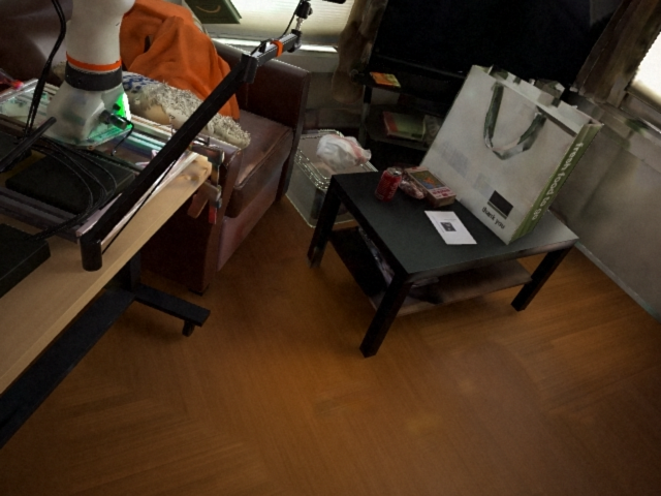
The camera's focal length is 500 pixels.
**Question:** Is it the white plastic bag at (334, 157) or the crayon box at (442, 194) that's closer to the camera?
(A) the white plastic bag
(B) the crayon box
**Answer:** B

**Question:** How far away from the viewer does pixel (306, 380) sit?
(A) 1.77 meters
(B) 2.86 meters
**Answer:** A

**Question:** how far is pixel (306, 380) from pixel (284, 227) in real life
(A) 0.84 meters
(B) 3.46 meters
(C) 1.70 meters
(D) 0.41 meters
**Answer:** A

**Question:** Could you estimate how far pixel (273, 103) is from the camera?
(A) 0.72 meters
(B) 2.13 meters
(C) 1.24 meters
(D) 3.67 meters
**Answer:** B

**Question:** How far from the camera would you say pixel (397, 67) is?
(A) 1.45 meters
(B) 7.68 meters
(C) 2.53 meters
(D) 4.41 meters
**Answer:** C

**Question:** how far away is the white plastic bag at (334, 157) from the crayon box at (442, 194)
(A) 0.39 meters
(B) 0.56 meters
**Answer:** B

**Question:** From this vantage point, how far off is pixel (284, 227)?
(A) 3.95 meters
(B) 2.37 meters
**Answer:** B

